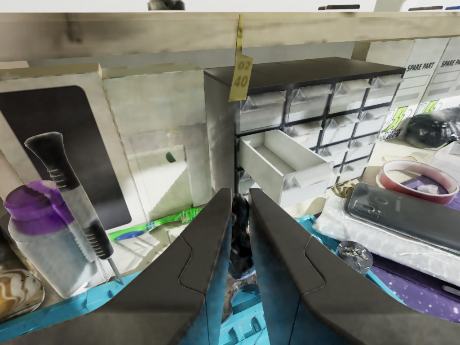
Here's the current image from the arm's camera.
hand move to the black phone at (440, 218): Right by 23 cm, down by 11 cm and forward by 12 cm.
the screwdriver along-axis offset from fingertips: 4 cm.
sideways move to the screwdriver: Left by 10 cm.
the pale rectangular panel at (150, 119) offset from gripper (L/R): Left by 8 cm.
